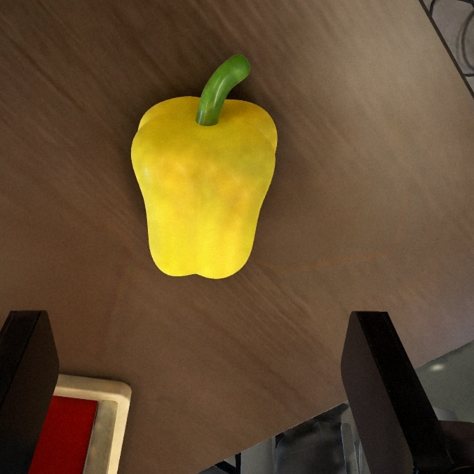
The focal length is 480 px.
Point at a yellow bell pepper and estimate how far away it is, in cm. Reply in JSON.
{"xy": [188, 170], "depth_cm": 13.6}
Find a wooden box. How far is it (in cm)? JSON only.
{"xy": [99, 457], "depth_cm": 21.9}
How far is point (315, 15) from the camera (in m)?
0.153
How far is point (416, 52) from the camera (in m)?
0.159
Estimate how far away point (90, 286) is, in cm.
21.5
